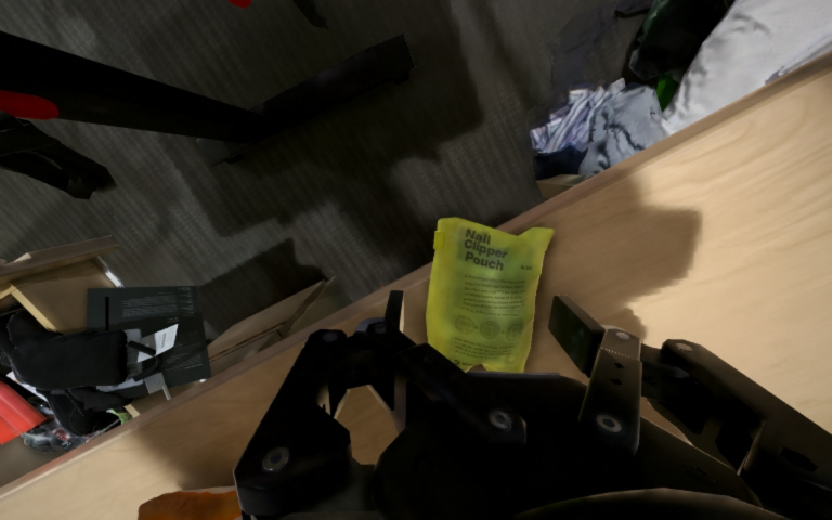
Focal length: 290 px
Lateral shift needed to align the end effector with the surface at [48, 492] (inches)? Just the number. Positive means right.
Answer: -13.7
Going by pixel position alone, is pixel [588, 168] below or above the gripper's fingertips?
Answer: above
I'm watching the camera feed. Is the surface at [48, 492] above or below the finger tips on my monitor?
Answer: below
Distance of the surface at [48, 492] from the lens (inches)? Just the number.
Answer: 9.6
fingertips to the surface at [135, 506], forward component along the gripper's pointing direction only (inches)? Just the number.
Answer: 0.4
